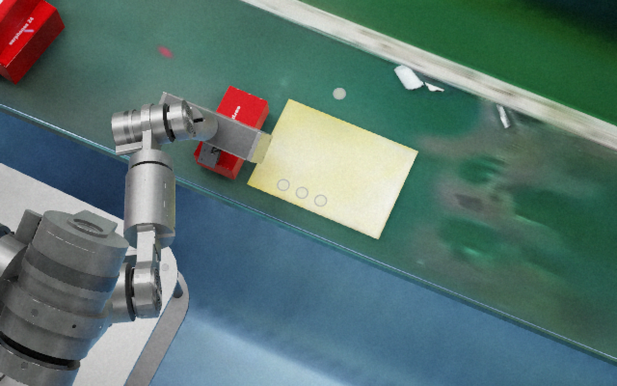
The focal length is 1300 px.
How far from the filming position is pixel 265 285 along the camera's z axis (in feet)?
8.305

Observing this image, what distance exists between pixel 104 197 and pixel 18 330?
1434mm

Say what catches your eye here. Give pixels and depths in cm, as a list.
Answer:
- white scrap (407, 75): 200.9 cm
- red box (17, 52): 197.3 cm
- yellow sheet (358, 184): 195.3 cm

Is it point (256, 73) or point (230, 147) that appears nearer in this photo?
point (230, 147)

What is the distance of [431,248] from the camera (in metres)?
1.920

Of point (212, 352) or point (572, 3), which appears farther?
point (212, 352)

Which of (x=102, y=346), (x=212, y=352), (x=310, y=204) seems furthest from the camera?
(x=212, y=352)

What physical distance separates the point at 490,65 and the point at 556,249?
31.2 cm

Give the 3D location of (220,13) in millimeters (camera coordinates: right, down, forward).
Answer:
(-139, -282, 2057)

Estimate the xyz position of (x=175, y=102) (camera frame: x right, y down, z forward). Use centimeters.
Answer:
(-16.9, -11.5, 165.8)

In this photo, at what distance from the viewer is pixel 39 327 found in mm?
1174

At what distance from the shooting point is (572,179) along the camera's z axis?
1949 mm

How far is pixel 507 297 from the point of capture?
189.2 cm

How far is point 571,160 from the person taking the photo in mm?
1959

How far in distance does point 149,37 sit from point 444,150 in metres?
0.496

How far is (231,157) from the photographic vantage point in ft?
6.297

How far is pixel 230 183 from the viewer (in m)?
1.962

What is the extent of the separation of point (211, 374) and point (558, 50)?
92.3 cm
